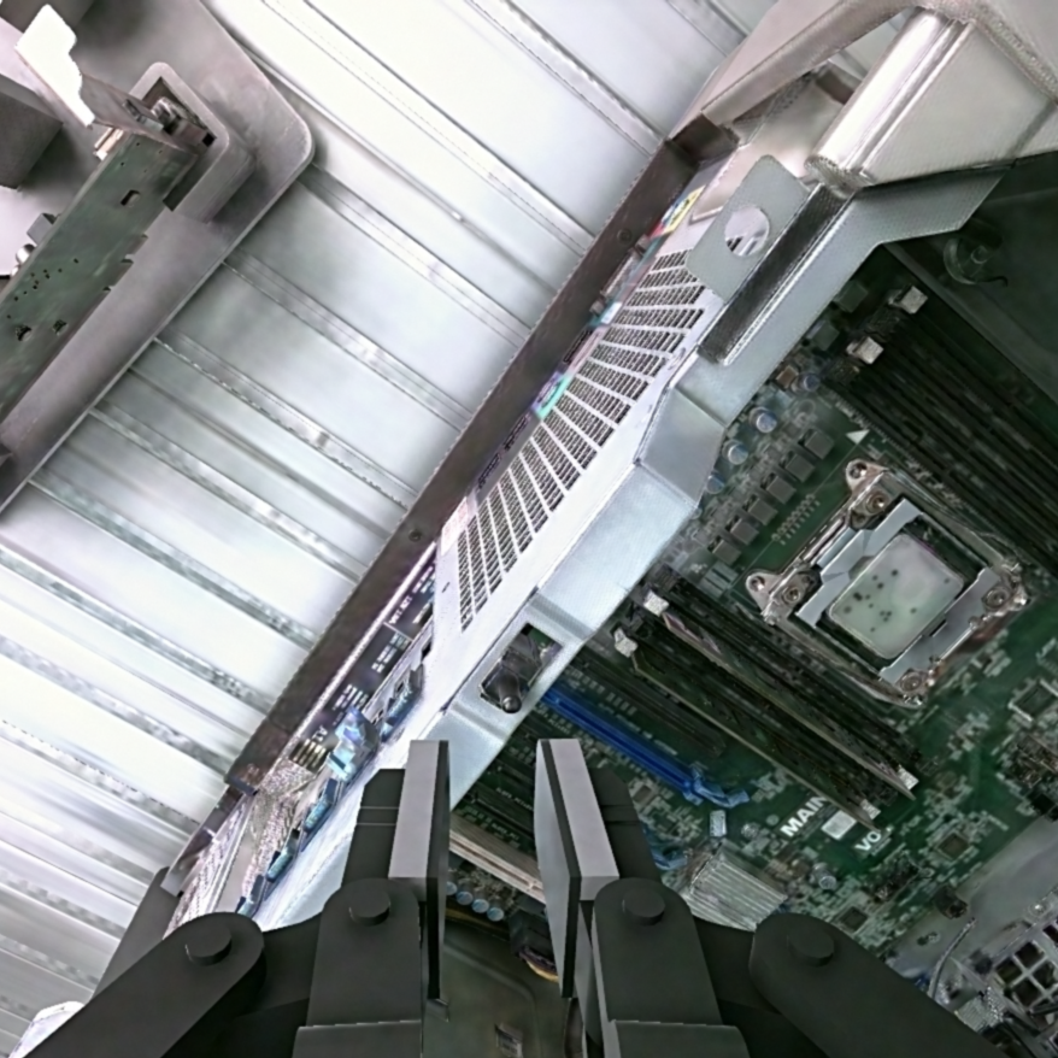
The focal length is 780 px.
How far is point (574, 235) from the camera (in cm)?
30.6
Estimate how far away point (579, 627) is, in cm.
16.5
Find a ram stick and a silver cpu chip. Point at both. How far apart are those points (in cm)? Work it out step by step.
Ram stick: at (745, 728), depth ≈ 32.2 cm
Silver cpu chip: at (867, 610), depth ≈ 31.8 cm
Difference across the image ≈ 6.8 cm
Depth difference = 32.2 - 31.8 = 0.4 cm
Straight-line distance = √(difference across the image² + depth difference²) = √(6.8² + 0.4²) = 6.8 cm
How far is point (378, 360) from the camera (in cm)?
32.2
